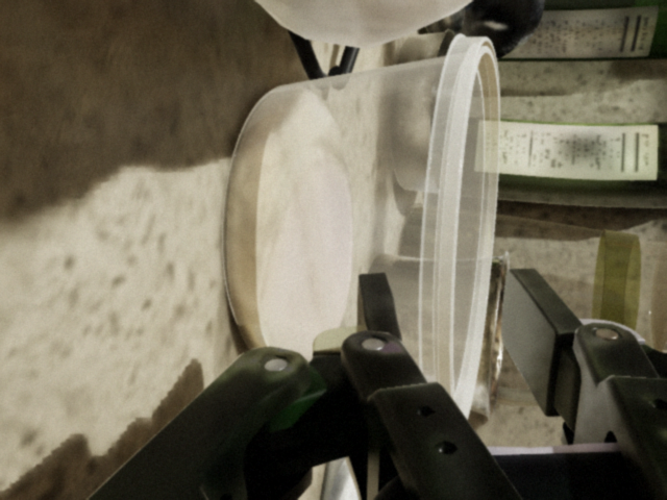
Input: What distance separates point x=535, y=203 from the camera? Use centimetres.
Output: 54.2 centimetres
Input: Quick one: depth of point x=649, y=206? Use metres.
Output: 0.499 metres
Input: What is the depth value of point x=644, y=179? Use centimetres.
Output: 46.7 centimetres
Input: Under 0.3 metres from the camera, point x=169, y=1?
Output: Yes
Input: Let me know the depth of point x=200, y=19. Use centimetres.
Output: 18.7 centimetres
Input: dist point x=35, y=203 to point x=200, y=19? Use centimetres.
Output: 8.3 centimetres
